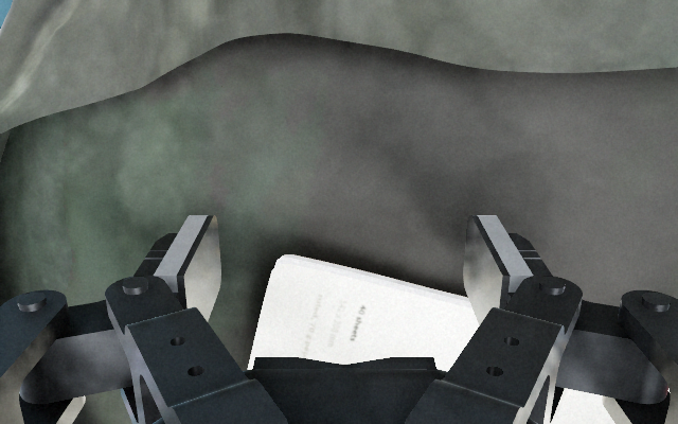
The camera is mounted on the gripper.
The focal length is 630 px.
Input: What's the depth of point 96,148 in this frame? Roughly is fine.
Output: 18 centimetres.
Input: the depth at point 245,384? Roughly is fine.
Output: 9 centimetres.
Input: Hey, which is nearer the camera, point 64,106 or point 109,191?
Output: Point 64,106.
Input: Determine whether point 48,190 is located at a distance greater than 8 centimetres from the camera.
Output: Yes.
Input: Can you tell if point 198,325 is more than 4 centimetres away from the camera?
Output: Yes.
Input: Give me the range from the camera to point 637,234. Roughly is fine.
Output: 18 centimetres.
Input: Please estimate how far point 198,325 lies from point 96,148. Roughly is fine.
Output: 10 centimetres.
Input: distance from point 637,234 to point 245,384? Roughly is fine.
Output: 14 centimetres.
